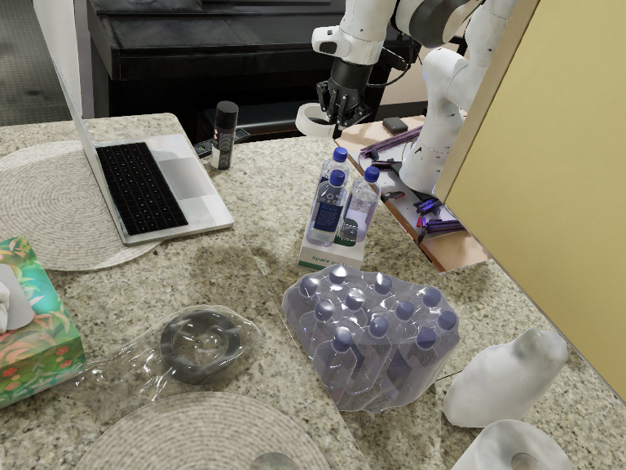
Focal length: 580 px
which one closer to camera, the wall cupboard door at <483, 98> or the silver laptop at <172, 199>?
The wall cupboard door is in front.
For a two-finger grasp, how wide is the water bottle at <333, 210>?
6.2 centimetres, roughly.
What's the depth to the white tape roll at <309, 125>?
It's 118.9 centimetres away.
